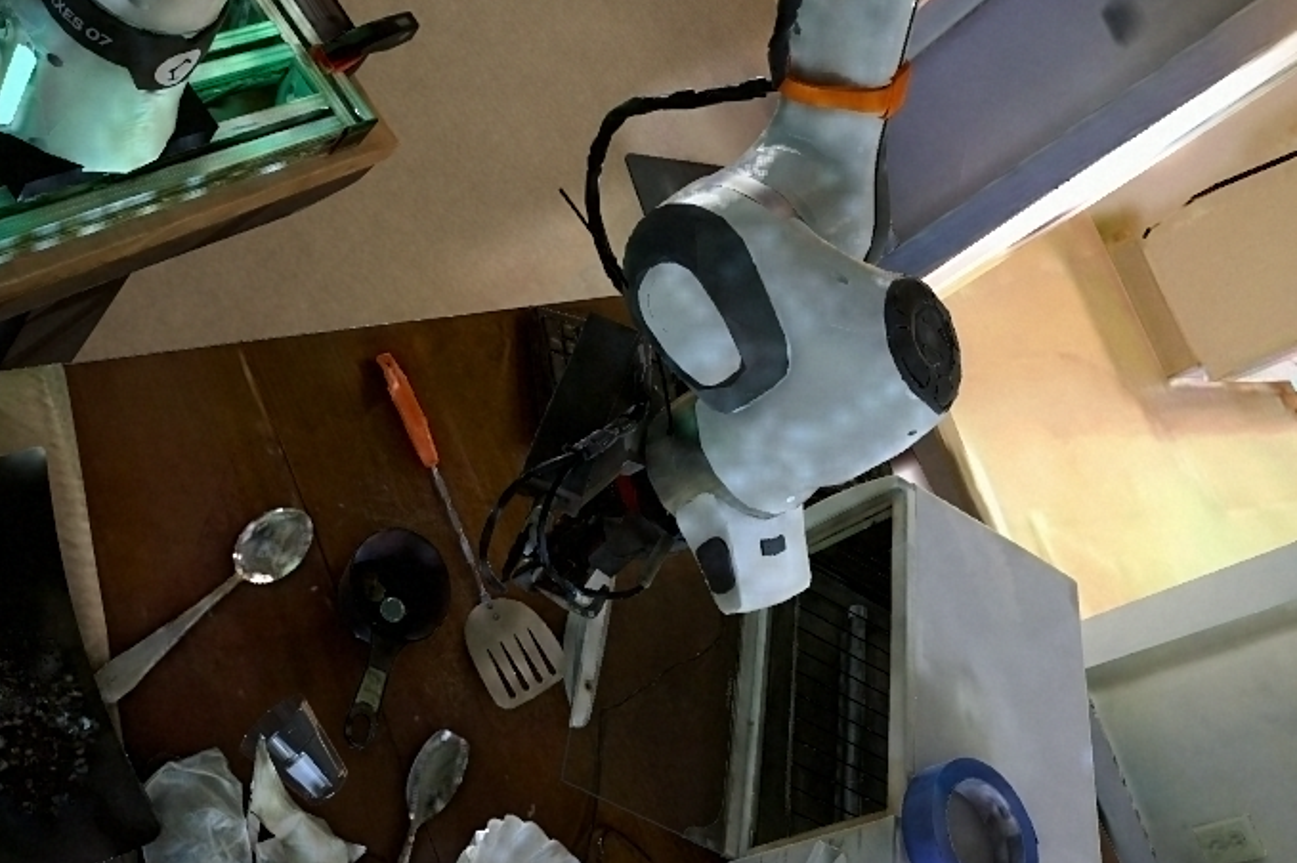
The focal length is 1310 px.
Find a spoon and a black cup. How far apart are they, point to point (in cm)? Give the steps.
Spoon: at (272, 531), depth ≈ 94.6 cm
Black cup: at (413, 569), depth ≈ 99.3 cm
Difference in the image plane ≈ 10.2 cm
Depth difference = 99.3 − 94.6 = 4.7 cm
Straight-line distance = √(difference in the image plane² + depth difference²) = √(10.2² + 4.7²) = 11.2 cm
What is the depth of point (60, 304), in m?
1.071
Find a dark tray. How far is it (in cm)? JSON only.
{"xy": [4, 709], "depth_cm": 78.7}
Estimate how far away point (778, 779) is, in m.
1.096
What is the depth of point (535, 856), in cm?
92.7
